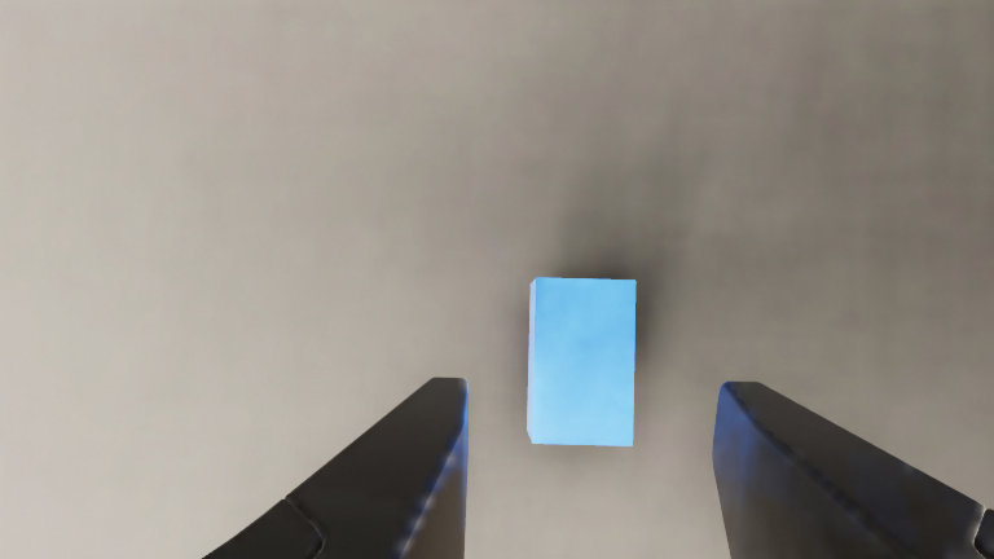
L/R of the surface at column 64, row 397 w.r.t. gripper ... Left.
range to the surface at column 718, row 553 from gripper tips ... 0.050 m.
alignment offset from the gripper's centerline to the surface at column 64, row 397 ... Left by 0.076 m; down by 0.015 m.
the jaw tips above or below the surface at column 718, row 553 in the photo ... Above.
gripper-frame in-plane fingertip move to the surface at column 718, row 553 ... Right by 0.023 m; down by 0.037 m.
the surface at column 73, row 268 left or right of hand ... Left.
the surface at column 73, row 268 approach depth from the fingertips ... 0.042 m.
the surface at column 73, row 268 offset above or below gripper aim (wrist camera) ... Up by 0.002 m.
